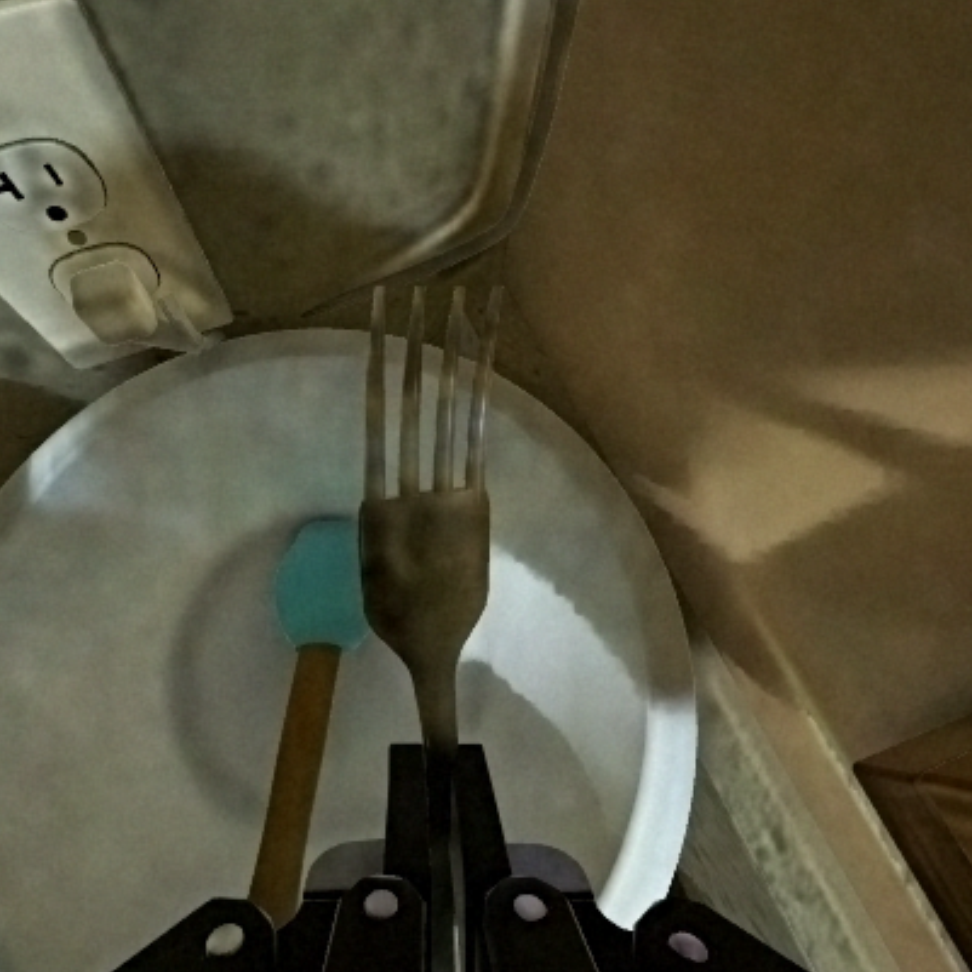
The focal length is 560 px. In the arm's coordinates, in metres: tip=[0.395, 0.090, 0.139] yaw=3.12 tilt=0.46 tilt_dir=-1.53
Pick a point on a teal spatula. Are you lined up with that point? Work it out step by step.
Teal spatula: at (301, 590)
Where the gripper would land: (428, 737)
Offset right in the image: about -0.066 m
Offset up in the image: about 0.072 m
Image right, in the arm's axes = (cos(yaw), sin(yaw)) = (cos(3.12), sin(3.12)) = (-1.000, 0.022)
Image up, in the arm's axes = (-sin(yaw), cos(yaw)) = (-0.022, -1.000)
Move = offset right * image right + offset up * image up = -0.066 * (-1.000, 0.022) + 0.072 * (-0.022, -1.000) = (0.064, -0.073) m
Target = tip + move = (0.395, 0.090) + (0.064, -0.073) = (0.459, 0.017) m
Length of the move = sqrt(0.064^2 + (-0.073)^2) = 0.097 m
Lined up (within 0.02 m)? 0.097 >= 0.02, so no
